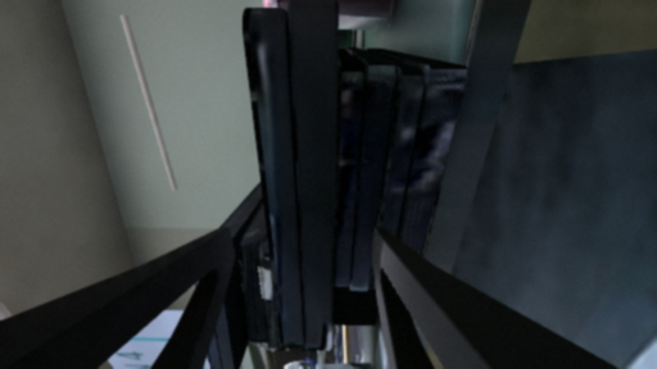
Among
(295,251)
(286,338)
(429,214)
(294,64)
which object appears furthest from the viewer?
(429,214)

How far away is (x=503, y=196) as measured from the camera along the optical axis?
29.3 centimetres

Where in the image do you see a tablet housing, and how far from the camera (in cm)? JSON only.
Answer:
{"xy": [300, 60], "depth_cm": 7.3}

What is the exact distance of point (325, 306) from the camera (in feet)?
0.389

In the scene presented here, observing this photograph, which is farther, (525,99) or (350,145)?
(525,99)

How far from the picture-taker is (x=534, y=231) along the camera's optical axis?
24.8 cm

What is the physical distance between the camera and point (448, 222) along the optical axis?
0.495 feet

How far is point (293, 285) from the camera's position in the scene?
11.1 centimetres

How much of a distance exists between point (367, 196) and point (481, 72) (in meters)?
0.081

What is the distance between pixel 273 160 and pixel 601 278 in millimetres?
254

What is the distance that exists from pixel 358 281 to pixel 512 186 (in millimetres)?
217

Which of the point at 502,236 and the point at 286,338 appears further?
the point at 502,236

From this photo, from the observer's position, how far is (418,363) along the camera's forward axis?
0.067 meters

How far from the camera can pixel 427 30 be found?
163mm

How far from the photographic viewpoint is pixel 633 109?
167 millimetres

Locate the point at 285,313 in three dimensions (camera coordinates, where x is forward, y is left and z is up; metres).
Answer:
(0.119, 0.020, -0.061)

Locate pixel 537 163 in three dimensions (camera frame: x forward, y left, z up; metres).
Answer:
(0.246, -0.203, 0.021)

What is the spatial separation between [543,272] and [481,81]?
0.723 feet
